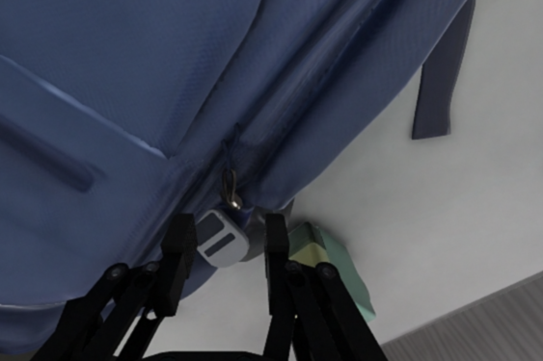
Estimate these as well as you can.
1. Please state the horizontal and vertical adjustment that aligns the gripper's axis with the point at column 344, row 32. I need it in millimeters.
48 mm right / 76 mm up
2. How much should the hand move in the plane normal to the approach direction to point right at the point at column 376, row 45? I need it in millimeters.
59 mm right / 71 mm up
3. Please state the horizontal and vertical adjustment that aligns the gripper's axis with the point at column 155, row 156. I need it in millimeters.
38 mm left / 23 mm up
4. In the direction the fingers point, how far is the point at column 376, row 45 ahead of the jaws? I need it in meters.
0.032 m
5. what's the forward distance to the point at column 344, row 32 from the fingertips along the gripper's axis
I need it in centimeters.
3.9 cm
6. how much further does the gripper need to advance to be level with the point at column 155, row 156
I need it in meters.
0.030 m
